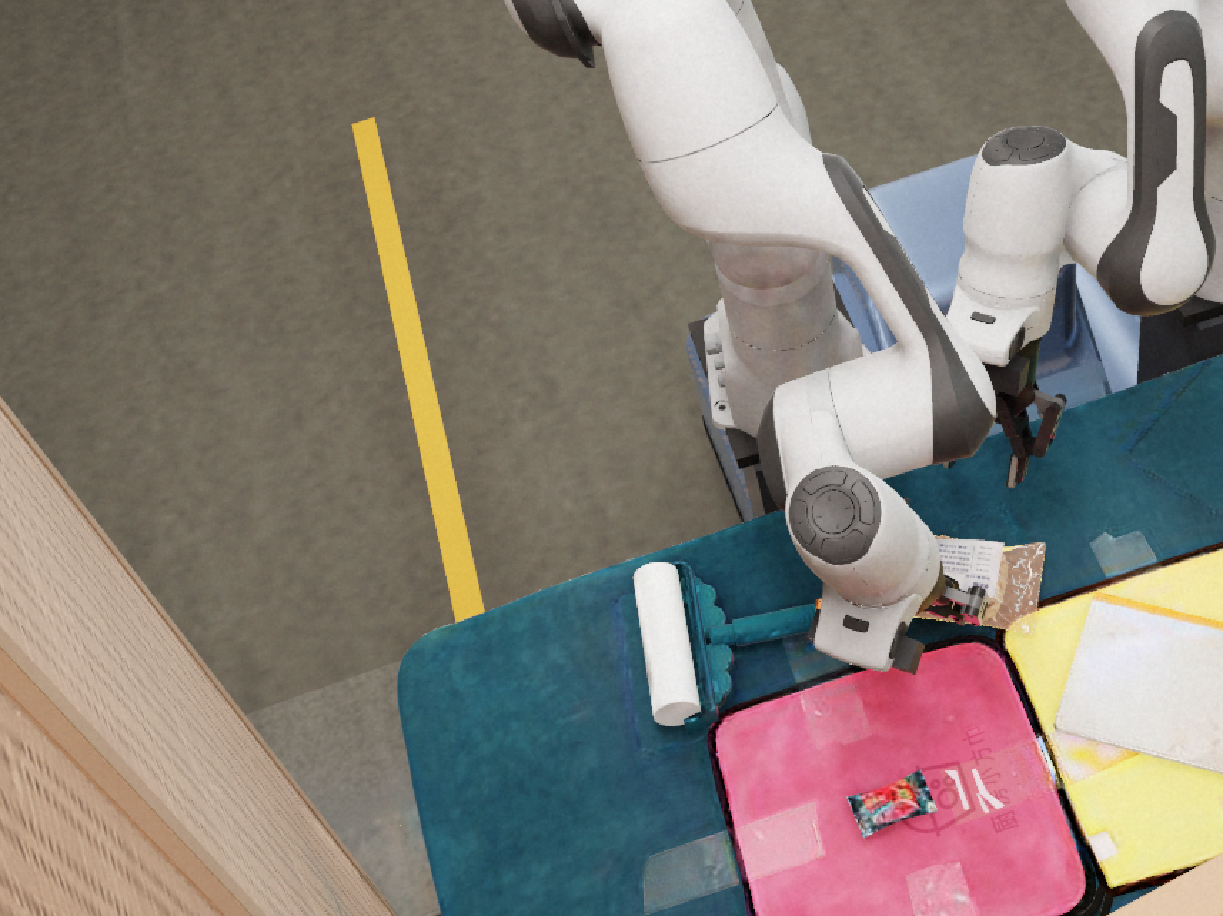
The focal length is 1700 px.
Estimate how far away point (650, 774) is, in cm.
156.6
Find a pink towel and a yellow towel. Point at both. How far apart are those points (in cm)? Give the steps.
Pink towel: pixel (958, 855), depth ≈ 147.8 cm
Yellow towel: pixel (1136, 801), depth ≈ 149.0 cm
Offset across the image ≈ 16.3 cm
Depth offset = 149.0 - 147.8 = 1.2 cm
Distance = √(offset across the image² + depth offset²) = √(16.3² + 1.2²) = 16.3 cm
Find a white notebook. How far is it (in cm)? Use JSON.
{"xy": [1188, 709], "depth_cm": 153.1}
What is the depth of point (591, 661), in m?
1.649
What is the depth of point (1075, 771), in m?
1.514
